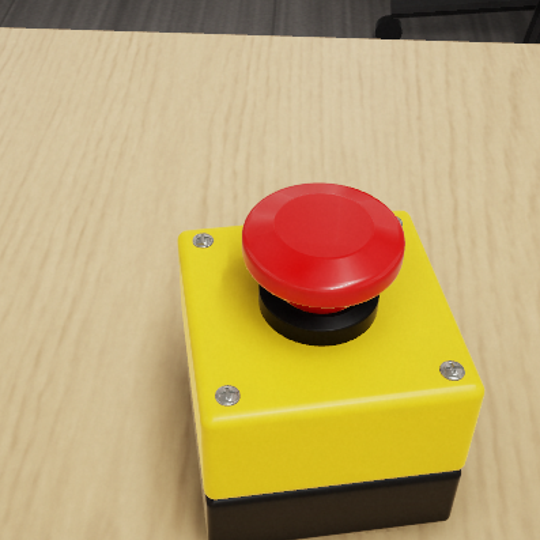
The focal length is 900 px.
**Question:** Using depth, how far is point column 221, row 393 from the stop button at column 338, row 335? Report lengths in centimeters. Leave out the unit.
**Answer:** 3.2

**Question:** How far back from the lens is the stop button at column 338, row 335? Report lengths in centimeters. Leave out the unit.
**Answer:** 22.1

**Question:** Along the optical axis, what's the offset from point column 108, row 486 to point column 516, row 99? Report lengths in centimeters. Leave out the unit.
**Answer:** 14.7

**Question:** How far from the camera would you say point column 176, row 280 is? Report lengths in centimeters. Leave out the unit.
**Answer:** 32.0

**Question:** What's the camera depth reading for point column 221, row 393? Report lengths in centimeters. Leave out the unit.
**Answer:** 21.1

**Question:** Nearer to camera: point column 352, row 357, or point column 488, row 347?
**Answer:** point column 352, row 357

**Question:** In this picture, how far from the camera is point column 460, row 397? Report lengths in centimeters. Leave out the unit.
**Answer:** 21.5

